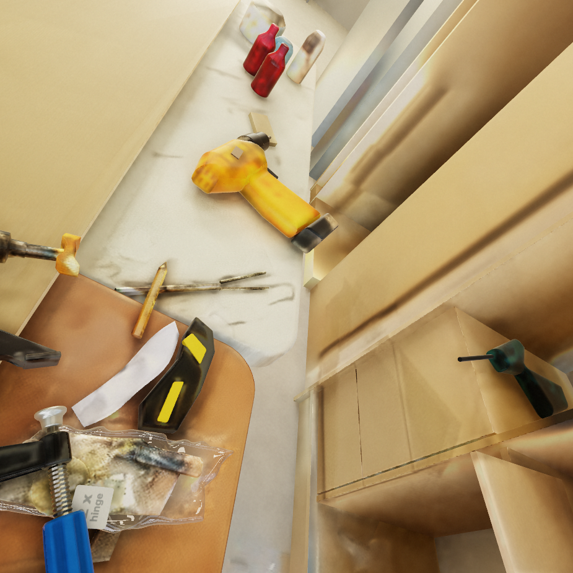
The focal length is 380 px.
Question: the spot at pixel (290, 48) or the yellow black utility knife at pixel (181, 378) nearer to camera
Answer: The yellow black utility knife at pixel (181, 378).

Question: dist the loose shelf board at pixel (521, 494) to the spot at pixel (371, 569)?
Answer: Approximately 646 mm.

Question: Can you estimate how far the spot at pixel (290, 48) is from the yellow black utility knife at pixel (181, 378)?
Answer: Approximately 963 mm.

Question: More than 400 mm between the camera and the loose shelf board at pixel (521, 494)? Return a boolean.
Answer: True

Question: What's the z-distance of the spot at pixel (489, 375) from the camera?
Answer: Approximately 898 mm.

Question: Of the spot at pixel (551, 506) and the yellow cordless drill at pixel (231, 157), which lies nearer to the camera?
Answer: The yellow cordless drill at pixel (231, 157).

